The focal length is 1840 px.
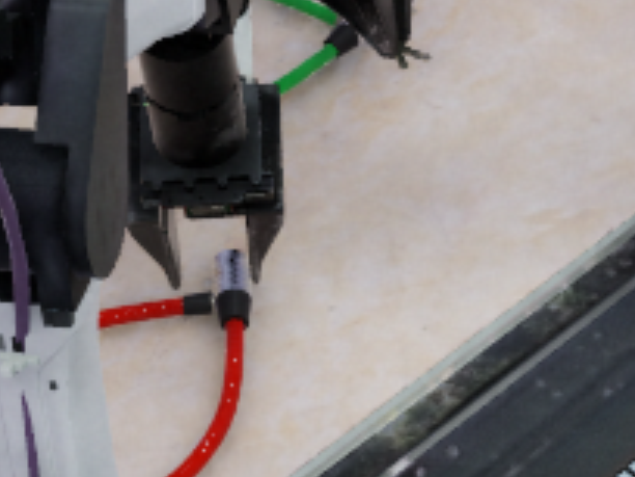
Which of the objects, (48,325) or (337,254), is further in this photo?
(337,254)

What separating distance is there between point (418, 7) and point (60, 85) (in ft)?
2.38

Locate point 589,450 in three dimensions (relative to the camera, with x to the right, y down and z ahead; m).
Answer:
(0.171, 0.133, 1.151)

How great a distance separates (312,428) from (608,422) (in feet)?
0.62

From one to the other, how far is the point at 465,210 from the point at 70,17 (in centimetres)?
57.2

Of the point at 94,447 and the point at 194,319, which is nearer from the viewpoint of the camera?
the point at 94,447

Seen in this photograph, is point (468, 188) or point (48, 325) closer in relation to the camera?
point (48, 325)

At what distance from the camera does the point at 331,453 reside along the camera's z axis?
117.3 cm

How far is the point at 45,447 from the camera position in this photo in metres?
0.84

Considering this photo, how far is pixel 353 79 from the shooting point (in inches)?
55.43

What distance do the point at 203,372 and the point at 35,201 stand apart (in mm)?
462

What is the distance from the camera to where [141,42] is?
894 millimetres

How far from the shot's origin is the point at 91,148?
30.12 inches

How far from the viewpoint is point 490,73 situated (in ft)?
4.60

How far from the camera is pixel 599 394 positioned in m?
1.18

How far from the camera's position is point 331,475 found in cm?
116.5

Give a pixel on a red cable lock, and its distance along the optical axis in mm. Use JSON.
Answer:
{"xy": [238, 272], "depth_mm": 1243}

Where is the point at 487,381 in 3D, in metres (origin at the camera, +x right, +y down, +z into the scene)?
(0.112, 0.094, 1.208)
